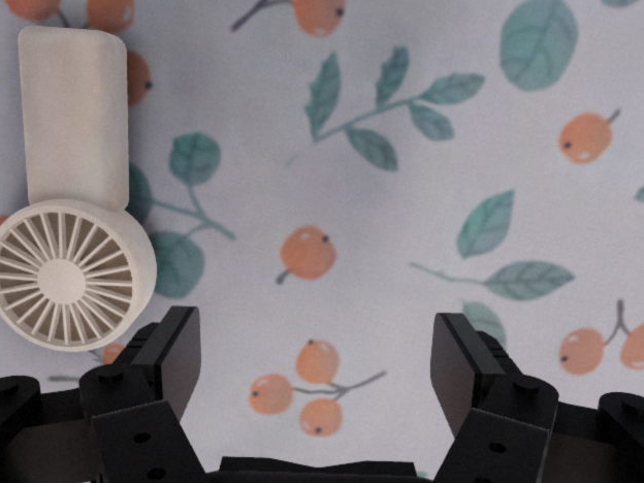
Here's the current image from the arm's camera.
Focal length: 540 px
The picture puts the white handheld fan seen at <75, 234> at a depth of 0.203 metres.
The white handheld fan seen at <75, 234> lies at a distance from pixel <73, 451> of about 0.120 metres.
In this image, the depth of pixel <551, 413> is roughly 0.099 metres.
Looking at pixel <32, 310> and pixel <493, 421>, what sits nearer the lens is pixel <493, 421>.
